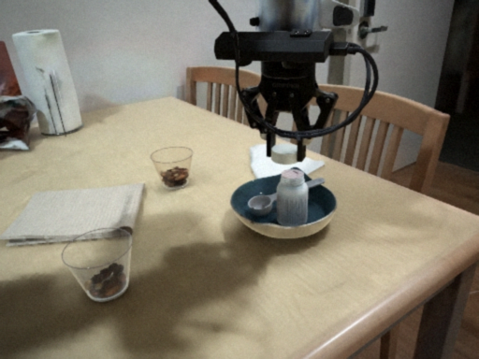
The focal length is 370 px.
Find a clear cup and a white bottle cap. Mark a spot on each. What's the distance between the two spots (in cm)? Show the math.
Clear cup: pixel (107, 246), depth ≈ 52.6 cm
White bottle cap: pixel (279, 151), depth ≈ 55.0 cm
Gap across the image ≈ 28.0 cm
Depth gap = 55.0 - 52.6 = 2.4 cm
Total distance = √(gap across the image² + depth gap²) = √(28.0² + 2.4²) = 28.1 cm
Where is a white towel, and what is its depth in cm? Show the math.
Pixel: (94, 208)
Opposite edges: (14, 219), (139, 208)
Apparent size = √((139 - 14)² + (219 - 208)²) = 125 px
Actual size ≈ 22.2 cm
Depth = focal length · actual size / apparent size = 370 · 22.2 / 125 = 65.7 cm
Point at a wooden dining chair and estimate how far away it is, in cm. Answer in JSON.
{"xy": [432, 128], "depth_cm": 82.2}
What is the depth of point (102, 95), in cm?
149.7
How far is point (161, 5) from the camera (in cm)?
150.5
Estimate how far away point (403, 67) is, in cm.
222.3
